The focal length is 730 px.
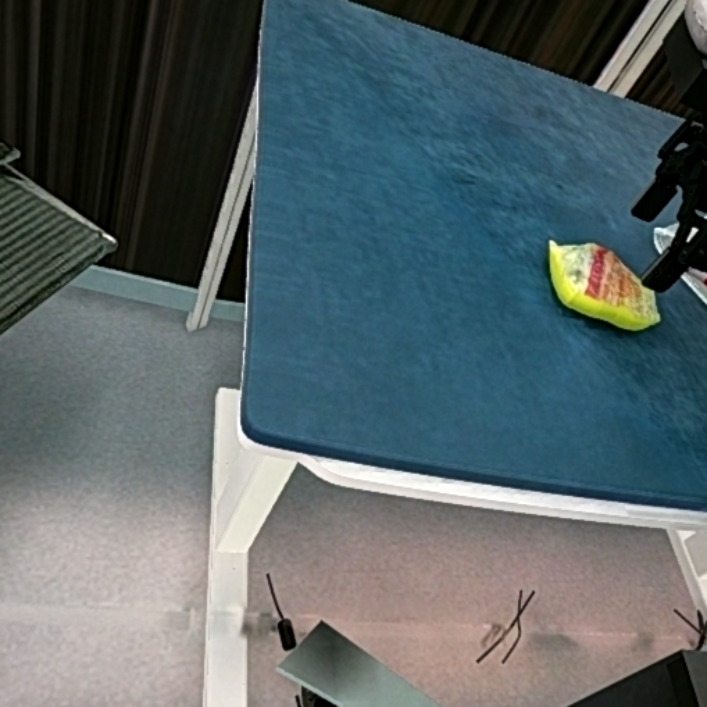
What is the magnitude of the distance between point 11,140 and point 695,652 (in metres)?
1.086

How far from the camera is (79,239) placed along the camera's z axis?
0.843 meters

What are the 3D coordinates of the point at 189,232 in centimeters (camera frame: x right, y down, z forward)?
(-27.2, -20.2, 122.5)

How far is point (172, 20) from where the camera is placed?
0.949 m

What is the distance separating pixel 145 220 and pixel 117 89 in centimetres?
23.4

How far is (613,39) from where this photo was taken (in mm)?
1064

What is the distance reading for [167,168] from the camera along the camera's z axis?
1.128m

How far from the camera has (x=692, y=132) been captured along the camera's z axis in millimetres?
579

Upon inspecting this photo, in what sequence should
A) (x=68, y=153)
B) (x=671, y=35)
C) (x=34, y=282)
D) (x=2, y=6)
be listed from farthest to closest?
1. (x=68, y=153)
2. (x=2, y=6)
3. (x=34, y=282)
4. (x=671, y=35)

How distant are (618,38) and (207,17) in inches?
23.41

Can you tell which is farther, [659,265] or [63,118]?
[63,118]

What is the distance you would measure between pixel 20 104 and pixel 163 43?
0.783 feet

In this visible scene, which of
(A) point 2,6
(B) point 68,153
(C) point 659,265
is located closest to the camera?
(C) point 659,265

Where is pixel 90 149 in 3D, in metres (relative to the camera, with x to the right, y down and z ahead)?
(-0.392, -0.306, 1.103)

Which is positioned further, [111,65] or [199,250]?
[199,250]

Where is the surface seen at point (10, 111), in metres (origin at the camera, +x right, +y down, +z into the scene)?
(-0.490, -0.346, 1.057)

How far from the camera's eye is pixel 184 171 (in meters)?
1.132

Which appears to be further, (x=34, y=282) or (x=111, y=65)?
(x=111, y=65)

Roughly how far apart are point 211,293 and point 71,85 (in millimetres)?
439

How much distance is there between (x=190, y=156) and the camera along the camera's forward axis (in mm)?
1111

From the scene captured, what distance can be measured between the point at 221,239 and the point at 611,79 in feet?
2.212

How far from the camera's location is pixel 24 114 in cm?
106.0

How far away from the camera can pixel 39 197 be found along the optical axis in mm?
861
